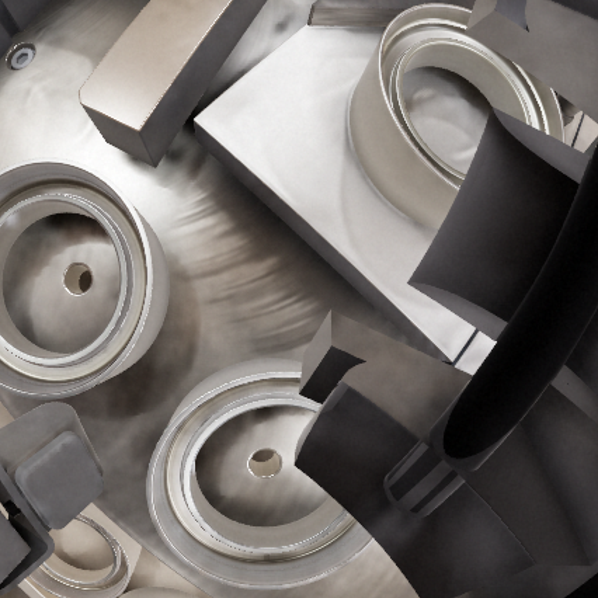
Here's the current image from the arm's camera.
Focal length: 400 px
Which is the more faraway one, the spot at (125,101) or the spot at (80,484)? Use a full sentence.
Between the spot at (125,101) and the spot at (80,484), the one lying at greater depth is the spot at (125,101).
How distant is the spot at (355,542) from the silver metal ring at (201,550)? Use a full sentence.
In the real scene, the silver metal ring at (201,550) and the spot at (355,542) are separated by 4.5 cm, point to point.
Give me the depth of the silver metal ring at (201,550). Use a full sentence.
In this image, the depth of the silver metal ring at (201,550) is roughly 10.6 cm.
camera distance: the spot at (55,194) less than the spot at (28,541)? (yes/no)
no
What is the true 3D distance from the spot at (28,541) to the spot at (125,101)? Use a full sentence.
The distance separating the spot at (28,541) and the spot at (125,101) is roughly 12.3 cm.
